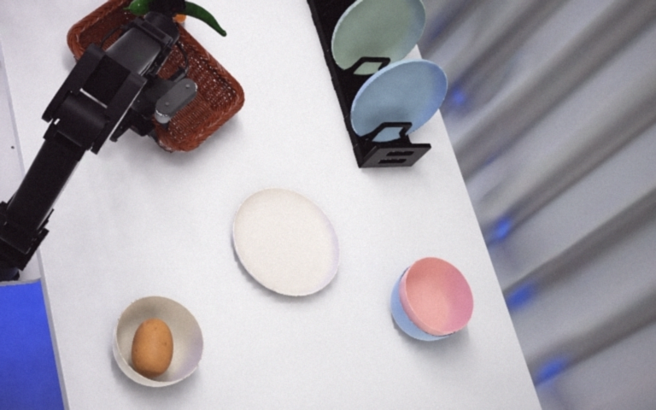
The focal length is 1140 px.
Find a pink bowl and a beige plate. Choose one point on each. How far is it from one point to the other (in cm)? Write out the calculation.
Pink bowl: pixel (448, 308), depth ≈ 205.1 cm
Beige plate: pixel (267, 219), depth ≈ 199.3 cm
Offset in the image plane ≈ 36.0 cm
Depth offset = 205.1 − 199.3 = 5.8 cm
Total distance = √(offset in the image plane² + depth offset²) = √(36.0² + 5.8²) = 36.5 cm
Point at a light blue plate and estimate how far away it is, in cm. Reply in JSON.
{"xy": [401, 95], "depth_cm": 215.1}
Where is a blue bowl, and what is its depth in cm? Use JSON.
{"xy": [413, 329], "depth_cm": 197.2}
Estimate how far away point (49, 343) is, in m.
2.52
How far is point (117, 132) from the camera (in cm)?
180.8
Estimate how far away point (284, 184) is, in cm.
204.9
